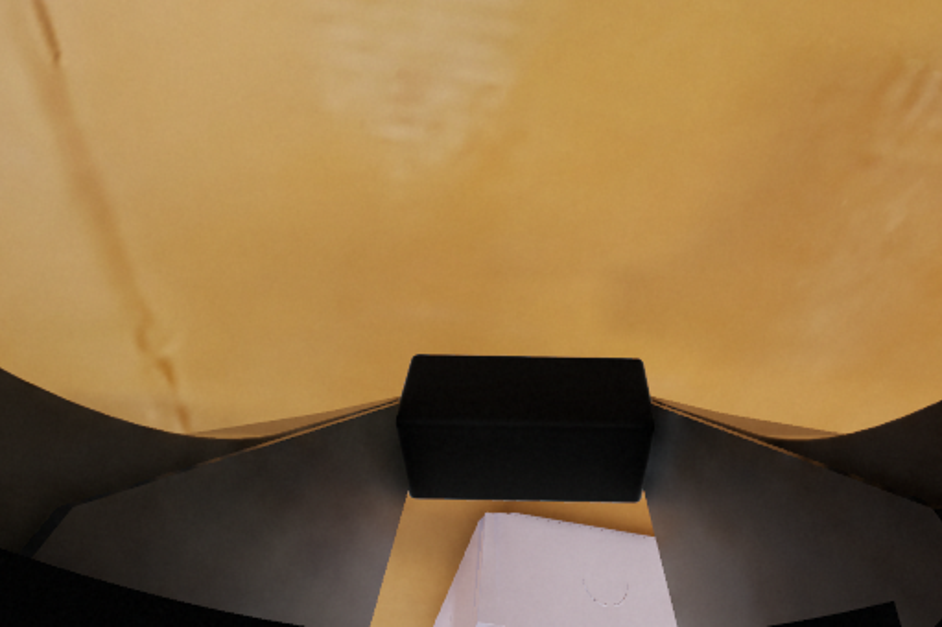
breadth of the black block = 0.031 m
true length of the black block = 0.049 m
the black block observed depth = 0.107 m
